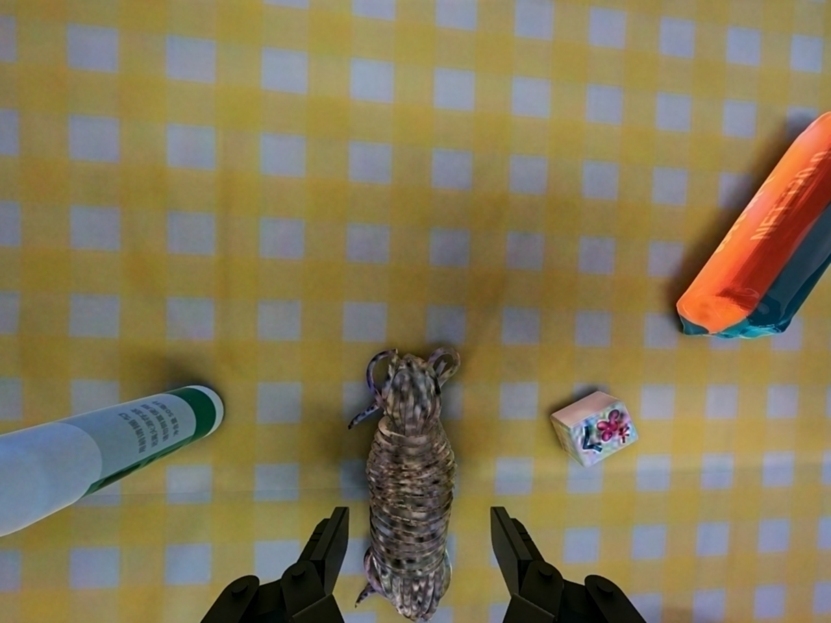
gap between jaw tips and the small block? Round it.
~12 centimetres
Is the point at (517,265) positioned to the left or right of the gripper in this frame?
Right
Which is nearer to the fingers' tips: the point at (348,561) or the point at (399,346)?
The point at (348,561)
Is the gripper going to be short of the point at (517,265) even after moving 2.4 centimetres in the direction it points?
No
